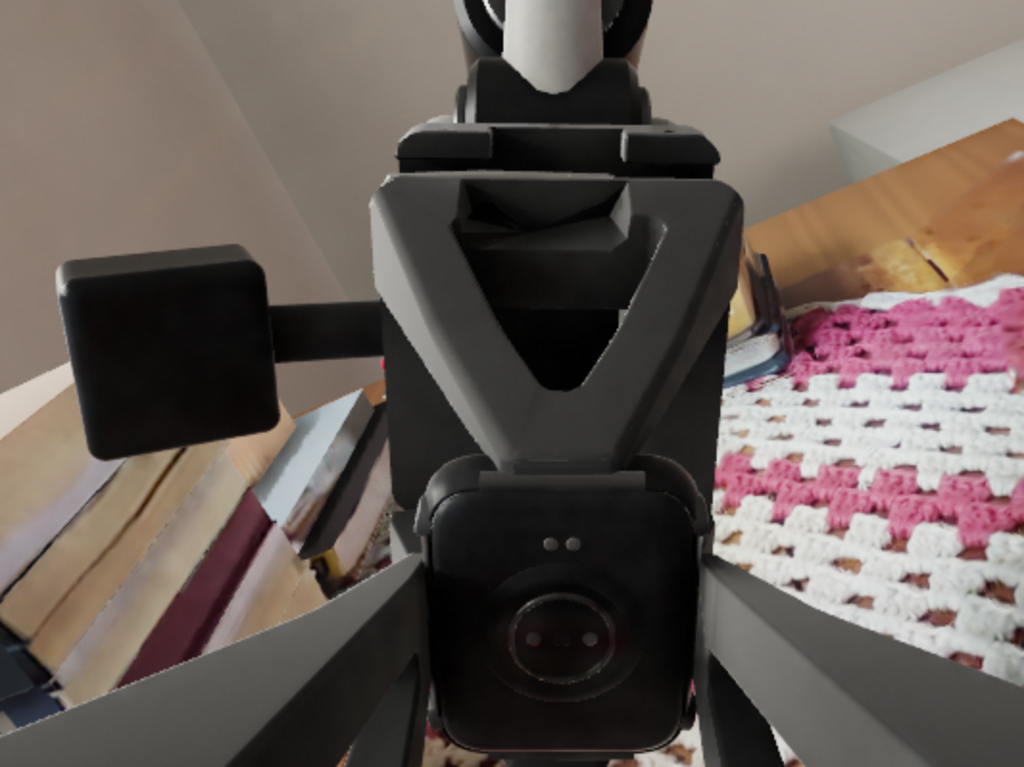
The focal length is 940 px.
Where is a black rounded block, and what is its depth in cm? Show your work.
Location: (575, 577)
Endpoints: (426, 606), (696, 606)
Span in the image = 696 − 426 = 270 px
Real span ≈ 3.5 cm
Depth = focal length × real span ÷ span in the image = 940 × 3.5 ÷ 270 = 12.2 cm
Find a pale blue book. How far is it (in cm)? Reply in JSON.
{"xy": [298, 464], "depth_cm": 57.2}
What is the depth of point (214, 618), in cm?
32.8
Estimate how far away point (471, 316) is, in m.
0.141
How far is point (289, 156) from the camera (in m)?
1.913
